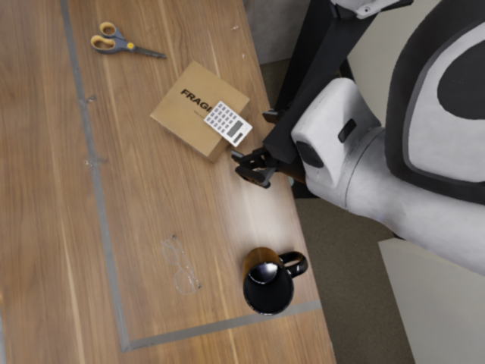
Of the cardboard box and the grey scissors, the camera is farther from the grey scissors.
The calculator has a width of 54 mm.
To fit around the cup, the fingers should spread 91 mm.
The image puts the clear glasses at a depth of 401 mm.
